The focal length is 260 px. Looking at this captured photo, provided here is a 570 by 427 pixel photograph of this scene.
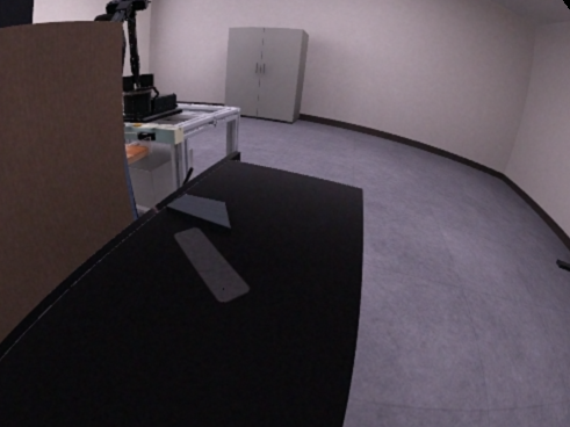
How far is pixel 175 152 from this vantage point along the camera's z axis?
26.12 inches

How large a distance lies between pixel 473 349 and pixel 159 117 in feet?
4.46

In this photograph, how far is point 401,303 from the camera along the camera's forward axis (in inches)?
34.81

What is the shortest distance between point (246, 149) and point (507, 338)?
2.23m

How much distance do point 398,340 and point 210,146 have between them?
2023 millimetres

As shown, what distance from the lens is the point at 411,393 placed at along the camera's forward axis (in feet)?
1.86

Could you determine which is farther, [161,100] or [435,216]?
[435,216]

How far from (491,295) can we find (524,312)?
0.806 feet

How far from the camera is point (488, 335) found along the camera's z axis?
0.74 m

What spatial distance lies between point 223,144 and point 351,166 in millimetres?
1147

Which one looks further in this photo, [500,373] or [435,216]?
[435,216]

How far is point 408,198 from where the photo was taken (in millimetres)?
1735

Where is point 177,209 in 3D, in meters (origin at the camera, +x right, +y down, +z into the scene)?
(-0.104, -0.004, 0.233)

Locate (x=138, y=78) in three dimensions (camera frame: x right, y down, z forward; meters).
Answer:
(-0.426, -0.412, 0.609)

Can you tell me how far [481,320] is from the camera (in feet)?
2.67

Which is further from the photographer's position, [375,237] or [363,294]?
[375,237]

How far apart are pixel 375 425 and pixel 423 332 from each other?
39.9cm

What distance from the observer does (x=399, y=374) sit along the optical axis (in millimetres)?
627

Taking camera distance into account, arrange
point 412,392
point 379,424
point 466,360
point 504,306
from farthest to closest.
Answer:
1. point 504,306
2. point 466,360
3. point 412,392
4. point 379,424

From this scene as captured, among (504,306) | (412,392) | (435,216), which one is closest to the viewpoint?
(412,392)

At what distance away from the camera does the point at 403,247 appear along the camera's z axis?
1.20 m

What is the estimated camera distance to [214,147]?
83.82 inches

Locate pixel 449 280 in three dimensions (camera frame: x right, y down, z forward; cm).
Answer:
(78.8, 30.4, 102.5)
